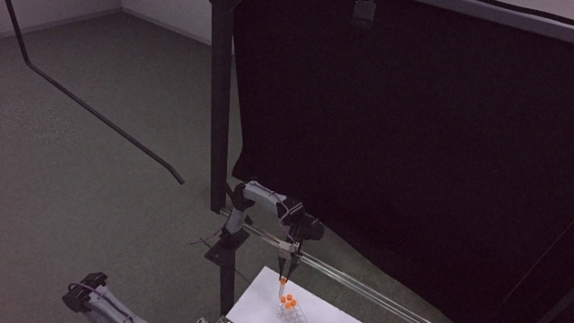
<question>How far is the point at (342, 85) from where the picture was taken?</question>
<answer>6.1 feet.</answer>
<question>How far is the point at (531, 301) from where the picture was taken?</question>
<answer>6.2 feet.</answer>
<question>How far is the point at (213, 242) from where the picture was taken?</question>
<answer>8.4 feet.</answer>
<question>How far is the point at (465, 217) from where the picture was taken?</question>
<answer>5.9 feet.</answer>
<question>How far is the point at (496, 175) from where the picture was taken?</question>
<answer>5.3 feet.</answer>
<question>How far is the point at (564, 124) from where the picture was taken?</question>
<answer>4.5 feet.</answer>
<question>Guess how far the point at (136, 204) is from the lens.</question>
<answer>9.0 feet.</answer>
